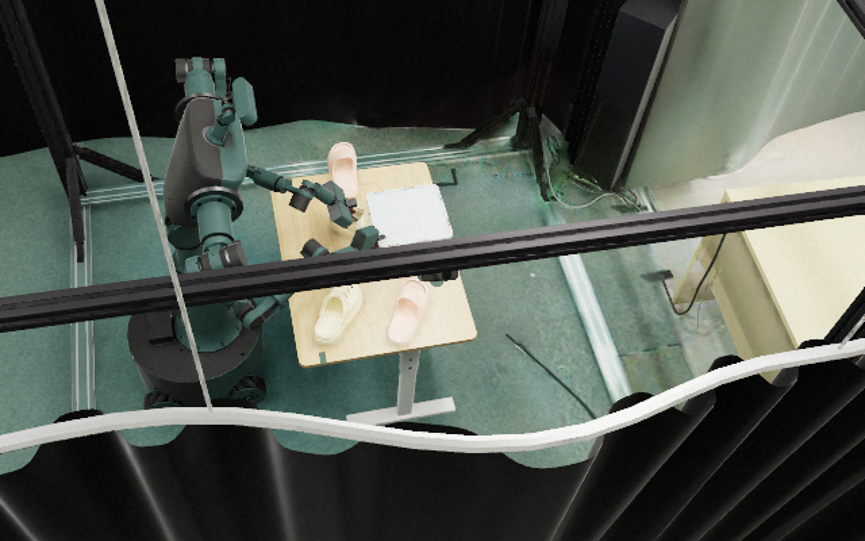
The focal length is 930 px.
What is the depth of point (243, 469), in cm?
147.8
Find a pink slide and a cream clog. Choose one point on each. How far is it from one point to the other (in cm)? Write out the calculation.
Pink slide: at (411, 309), depth ≈ 314.8 cm
Cream clog: at (338, 309), depth ≈ 312.4 cm
Gap across the image ≈ 24.5 cm
Depth gap = 314.8 − 312.4 = 2.4 cm
Straight-line distance = √(gap across the image² + depth gap²) = √(24.5² + 2.4²) = 24.6 cm
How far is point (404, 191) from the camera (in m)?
3.252
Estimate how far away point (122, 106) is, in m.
4.188
